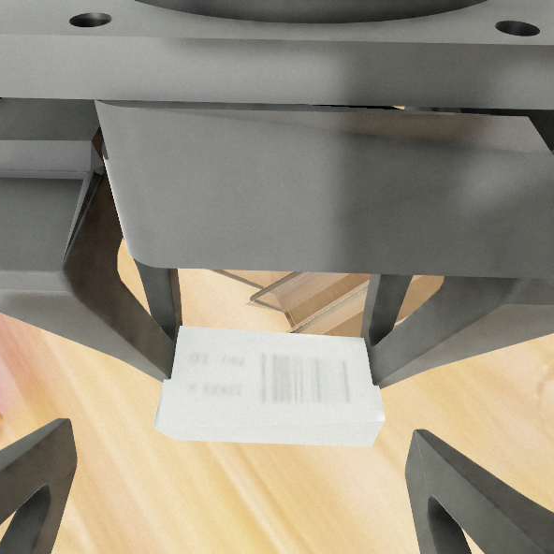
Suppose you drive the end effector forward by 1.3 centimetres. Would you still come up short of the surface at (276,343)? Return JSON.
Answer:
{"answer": true}
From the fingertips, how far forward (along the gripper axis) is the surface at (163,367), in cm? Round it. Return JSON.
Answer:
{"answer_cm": 1}
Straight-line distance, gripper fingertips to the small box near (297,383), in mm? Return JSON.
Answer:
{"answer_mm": 22}
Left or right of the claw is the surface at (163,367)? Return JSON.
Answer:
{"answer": "left"}
